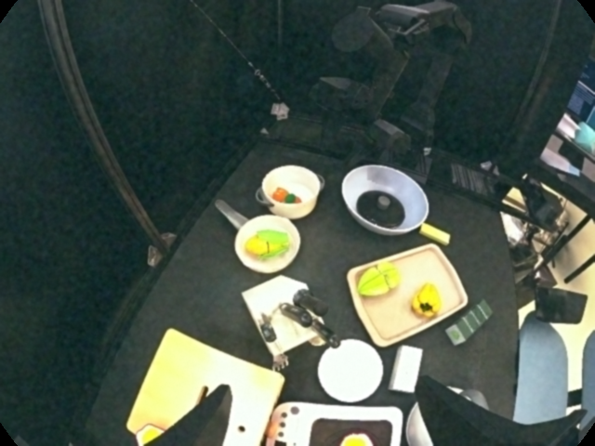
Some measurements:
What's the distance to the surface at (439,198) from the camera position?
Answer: It's 56.2 centimetres away.
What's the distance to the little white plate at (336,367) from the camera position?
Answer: It's 32.7 centimetres away.
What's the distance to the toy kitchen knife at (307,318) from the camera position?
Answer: It's 21.1 centimetres away.
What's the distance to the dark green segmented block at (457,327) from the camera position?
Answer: It's 32.4 centimetres away.
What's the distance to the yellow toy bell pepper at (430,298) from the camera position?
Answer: It's 34.8 centimetres away.
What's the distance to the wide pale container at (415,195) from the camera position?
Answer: It's 51.6 centimetres away.
